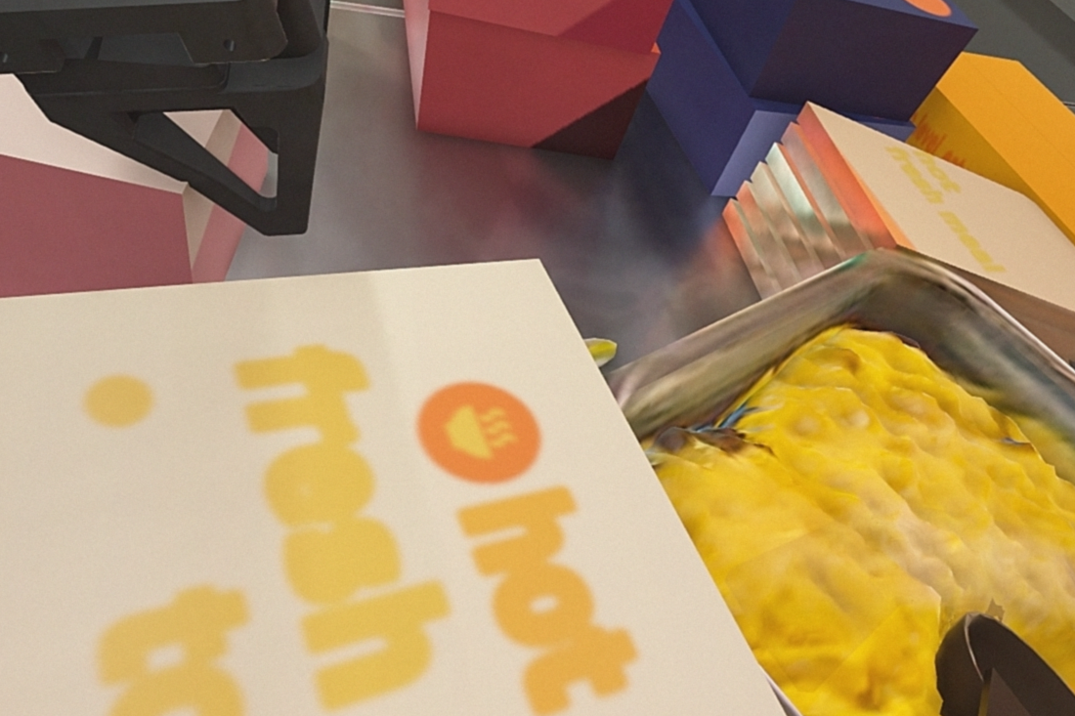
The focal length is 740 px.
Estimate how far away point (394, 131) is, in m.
0.363
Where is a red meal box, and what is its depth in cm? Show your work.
Location: (599, 96)
Opposite edges: (409, 55), (635, 109)
Size in pixels = √((635 - 409)² + (109 - 55)²) = 232 px
Actual size ≈ 11.7 cm
Distance = focal length × actual size / size in pixels = 740 × 11.7 / 232 = 37.3 cm
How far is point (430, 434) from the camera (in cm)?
13.7
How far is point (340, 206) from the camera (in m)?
0.322
